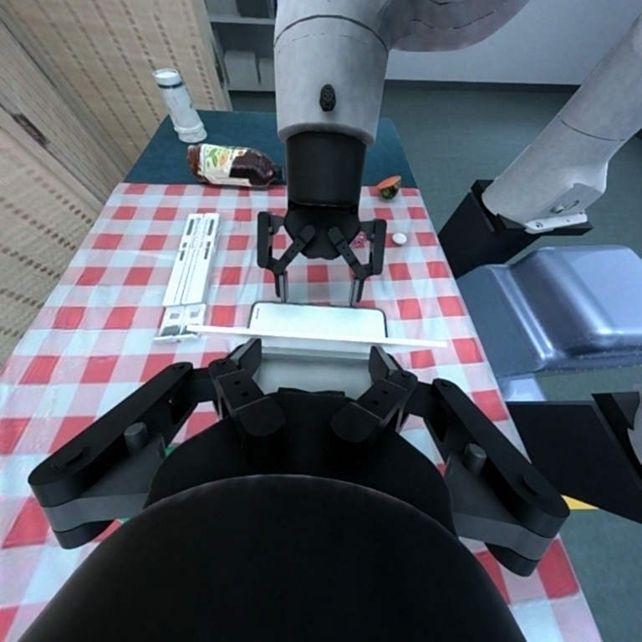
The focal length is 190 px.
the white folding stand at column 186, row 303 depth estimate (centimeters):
30.7
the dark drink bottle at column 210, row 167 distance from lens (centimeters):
40.1
